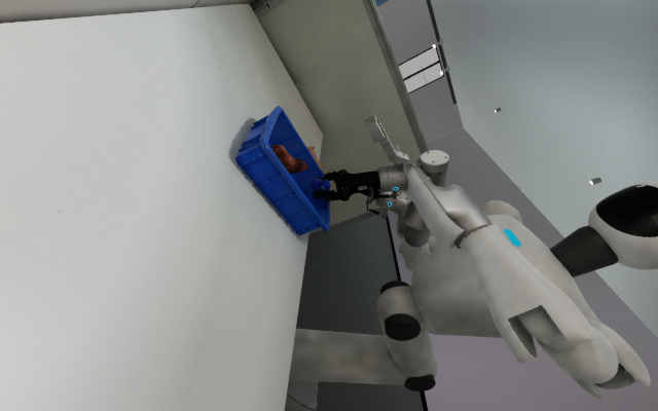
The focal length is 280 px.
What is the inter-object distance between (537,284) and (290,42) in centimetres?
98.7

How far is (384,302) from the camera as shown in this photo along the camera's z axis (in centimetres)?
84.8

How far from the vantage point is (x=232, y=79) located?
0.609 meters

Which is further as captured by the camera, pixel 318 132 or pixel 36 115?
pixel 318 132

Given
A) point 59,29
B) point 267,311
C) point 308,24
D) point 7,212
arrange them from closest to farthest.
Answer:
point 7,212 → point 59,29 → point 267,311 → point 308,24

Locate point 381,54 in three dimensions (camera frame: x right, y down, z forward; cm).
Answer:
(18.6, -52.8, 97.1)

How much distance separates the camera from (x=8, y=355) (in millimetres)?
182

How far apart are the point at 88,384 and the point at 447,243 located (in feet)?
1.721

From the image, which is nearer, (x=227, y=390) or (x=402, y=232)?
(x=227, y=390)

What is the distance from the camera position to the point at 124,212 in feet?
0.939

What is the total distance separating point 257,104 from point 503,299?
2.120ft

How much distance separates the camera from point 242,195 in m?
0.482

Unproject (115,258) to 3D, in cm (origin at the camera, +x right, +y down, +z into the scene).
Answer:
(-20.2, 5.0, 26.2)

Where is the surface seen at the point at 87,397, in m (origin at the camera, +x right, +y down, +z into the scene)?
(-0.182, 0.145, 0.209)

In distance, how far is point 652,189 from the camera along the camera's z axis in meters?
0.607

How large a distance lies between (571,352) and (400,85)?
903 mm

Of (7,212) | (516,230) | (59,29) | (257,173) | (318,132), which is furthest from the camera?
(318,132)

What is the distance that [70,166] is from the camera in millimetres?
256

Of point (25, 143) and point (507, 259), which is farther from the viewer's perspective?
point (507, 259)

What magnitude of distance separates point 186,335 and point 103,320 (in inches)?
3.33

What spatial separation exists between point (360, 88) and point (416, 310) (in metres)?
0.794

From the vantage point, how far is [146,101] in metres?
0.366

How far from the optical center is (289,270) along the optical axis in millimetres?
532
